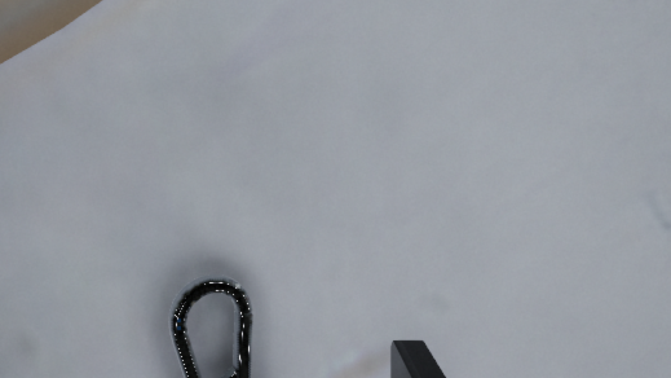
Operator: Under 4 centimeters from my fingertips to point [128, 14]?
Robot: No
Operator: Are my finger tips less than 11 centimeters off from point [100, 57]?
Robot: Yes
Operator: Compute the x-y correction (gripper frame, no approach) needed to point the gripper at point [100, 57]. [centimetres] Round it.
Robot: 3 centimeters to the left; 7 centimeters up.
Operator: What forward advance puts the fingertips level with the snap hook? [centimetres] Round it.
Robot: Roughly 2 centimeters.
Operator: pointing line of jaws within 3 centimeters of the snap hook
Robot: Yes
